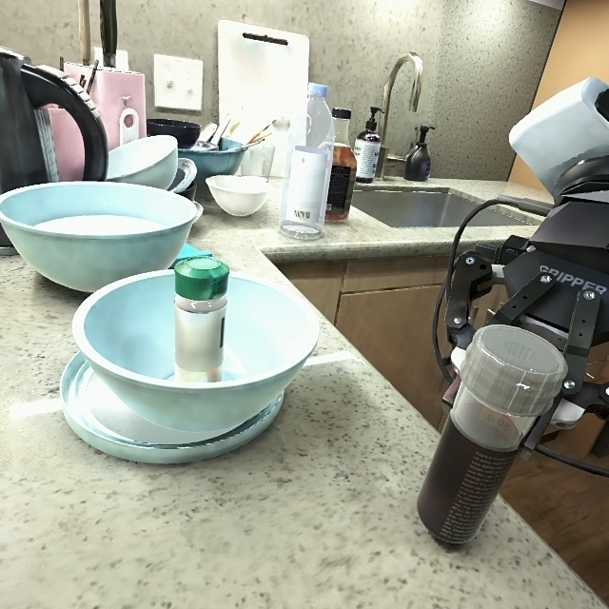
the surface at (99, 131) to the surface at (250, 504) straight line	520 mm.
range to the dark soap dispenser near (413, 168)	1505 mm.
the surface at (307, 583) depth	261 mm.
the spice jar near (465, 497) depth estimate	266 mm.
